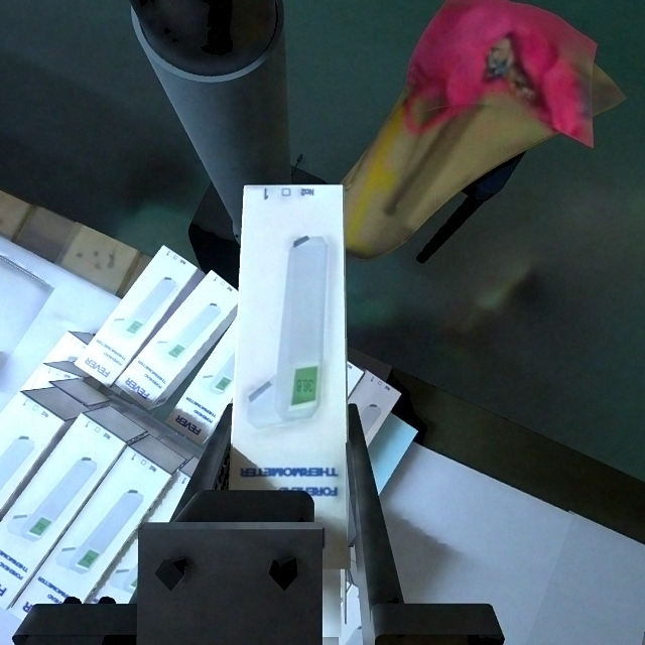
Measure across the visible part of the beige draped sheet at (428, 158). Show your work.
Actual span ≈ 21.6 cm
Opposite edges: (392, 108), (454, 195)
Apparent span = √((454 - 392)² + (195 - 108)²) = 107 px
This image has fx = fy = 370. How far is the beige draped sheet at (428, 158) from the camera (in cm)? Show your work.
Distance = focal length · actual span / apparent span = 370 · 21.6 / 107 = 74.7 cm
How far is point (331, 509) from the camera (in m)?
0.136
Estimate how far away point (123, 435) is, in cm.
31.2
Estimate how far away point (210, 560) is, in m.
0.054
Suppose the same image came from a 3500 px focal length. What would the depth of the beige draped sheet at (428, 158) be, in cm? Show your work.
Distance = focal length · actual span / apparent span = 3500 · 21.6 / 107 = 706.5 cm
